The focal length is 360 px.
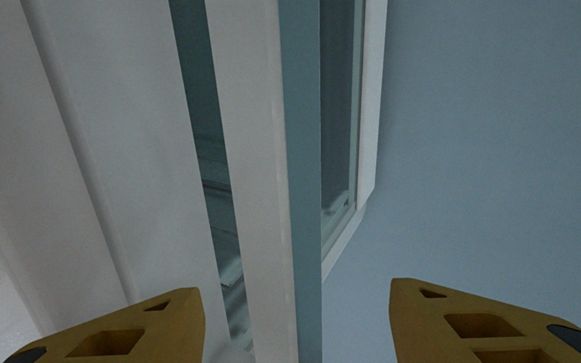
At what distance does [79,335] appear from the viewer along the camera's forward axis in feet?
0.223

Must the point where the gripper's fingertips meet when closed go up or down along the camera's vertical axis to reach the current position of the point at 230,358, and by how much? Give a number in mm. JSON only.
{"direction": "down", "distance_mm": 38}

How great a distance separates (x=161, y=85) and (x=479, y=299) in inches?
3.50

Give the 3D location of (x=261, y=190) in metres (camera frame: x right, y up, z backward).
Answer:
(-0.006, -0.002, -0.073)

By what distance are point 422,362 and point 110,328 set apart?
0.060 metres

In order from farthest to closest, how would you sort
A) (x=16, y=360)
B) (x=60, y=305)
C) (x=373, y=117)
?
(x=373, y=117), (x=60, y=305), (x=16, y=360)

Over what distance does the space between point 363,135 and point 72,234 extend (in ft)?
0.694

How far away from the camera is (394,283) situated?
89 mm

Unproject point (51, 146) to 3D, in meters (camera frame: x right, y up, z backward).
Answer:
(-0.049, 0.007, -0.075)

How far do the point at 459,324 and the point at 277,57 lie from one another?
0.200 feet

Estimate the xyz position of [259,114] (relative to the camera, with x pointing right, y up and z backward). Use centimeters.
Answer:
(-0.6, 1.2, -6.5)

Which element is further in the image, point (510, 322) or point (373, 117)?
point (373, 117)

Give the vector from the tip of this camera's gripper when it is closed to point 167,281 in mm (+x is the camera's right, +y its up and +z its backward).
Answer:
(-38, 0, -14)

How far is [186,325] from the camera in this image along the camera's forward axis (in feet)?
0.264

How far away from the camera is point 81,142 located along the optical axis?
79 millimetres

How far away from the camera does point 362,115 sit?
255mm

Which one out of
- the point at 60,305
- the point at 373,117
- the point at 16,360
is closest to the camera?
the point at 16,360

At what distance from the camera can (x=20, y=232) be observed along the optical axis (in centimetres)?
7.3

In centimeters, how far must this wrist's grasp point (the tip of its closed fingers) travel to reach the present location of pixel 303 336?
1.2

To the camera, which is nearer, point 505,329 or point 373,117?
point 505,329

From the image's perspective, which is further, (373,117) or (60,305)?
(373,117)

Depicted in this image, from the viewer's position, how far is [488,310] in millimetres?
70

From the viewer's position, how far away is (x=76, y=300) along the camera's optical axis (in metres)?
0.087

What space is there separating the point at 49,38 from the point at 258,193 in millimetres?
49

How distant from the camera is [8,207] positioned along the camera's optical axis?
0.070m

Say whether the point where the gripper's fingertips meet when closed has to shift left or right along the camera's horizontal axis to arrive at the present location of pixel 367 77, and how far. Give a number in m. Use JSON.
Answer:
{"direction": "right", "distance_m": 0.050}
